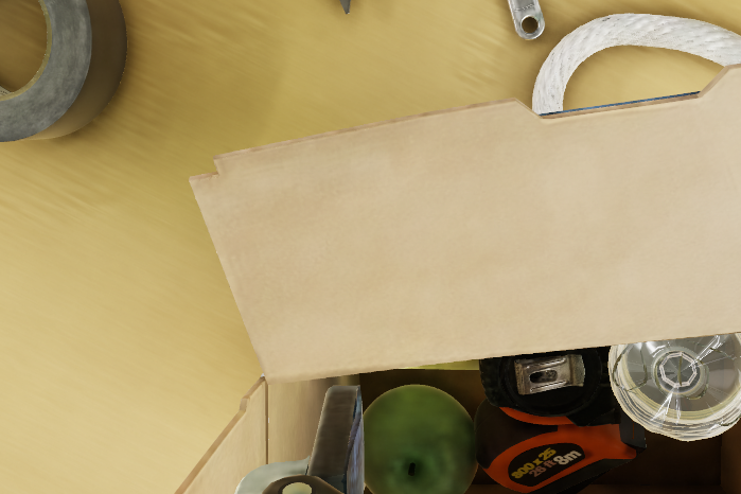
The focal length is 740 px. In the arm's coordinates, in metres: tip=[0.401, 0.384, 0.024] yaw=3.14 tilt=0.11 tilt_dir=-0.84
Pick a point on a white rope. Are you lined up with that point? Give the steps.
White rope: at (709, 48)
Going straight down, the gripper lands at: (524, 320)
Error right in the image ~ 0.121 m
Error up in the image ~ 0.096 m
Image right, in the arm's axes = (cos(yaw), sin(yaw)) = (cos(3.14), sin(3.14)) = (-1.000, 0.002)
Image up, in the arm's axes = (-sin(yaw), cos(yaw)) = (-0.002, -1.000)
Move = error right * image right + error up * image up = 0.121 * (-1.000, 0.002) + 0.096 * (-0.002, -1.000) = (-0.121, -0.096) m
Target = tip + move = (0.401, 0.384) + (-0.121, -0.096) = (0.280, 0.288) m
Distance to move = sqrt((-0.121)**2 + (-0.096)**2) = 0.154 m
Lined up (within 0.02 m)? 0.154 >= 0.02, so no
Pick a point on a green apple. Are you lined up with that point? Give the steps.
Green apple: at (419, 451)
Going straight down, the gripper lands at: (524, 320)
Error right in the image ~ -0.041 m
Error up in the image ~ -0.124 m
Image right, in the arm's axes = (cos(yaw), sin(yaw)) = (cos(3.14), sin(3.14)) = (-1.000, 0.002)
Image up, in the arm's axes = (-sin(yaw), cos(yaw)) = (-0.002, -1.000)
Move = error right * image right + error up * image up = -0.041 * (-1.000, 0.002) + (-0.124) * (-0.002, -1.000) = (0.041, 0.124) m
Target = tip + move = (0.401, 0.384) + (0.041, 0.124) = (0.442, 0.508) m
Distance to move = sqrt(0.041**2 + 0.124**2) = 0.131 m
Lined up (within 0.02 m)? 0.131 >= 0.02, so no
